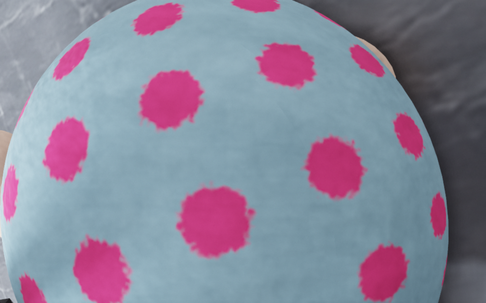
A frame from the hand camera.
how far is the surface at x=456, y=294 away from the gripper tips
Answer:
5.4 cm
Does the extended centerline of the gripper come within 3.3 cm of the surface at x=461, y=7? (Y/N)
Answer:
N
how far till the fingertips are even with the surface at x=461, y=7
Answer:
4.5 cm
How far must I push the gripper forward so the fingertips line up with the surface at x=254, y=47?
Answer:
1.1 cm
